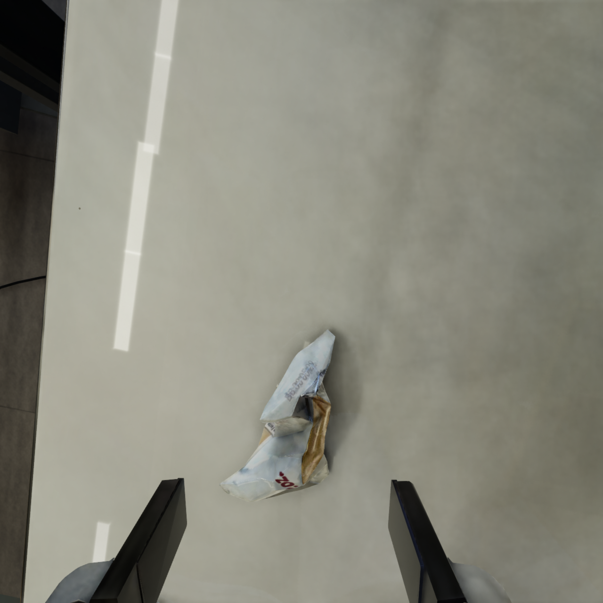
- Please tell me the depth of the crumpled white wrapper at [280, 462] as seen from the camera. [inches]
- Approximately 6 in.
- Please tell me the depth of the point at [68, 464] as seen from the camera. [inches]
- Approximately 8 in.
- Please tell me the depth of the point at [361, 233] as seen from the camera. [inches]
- Approximately 7 in.
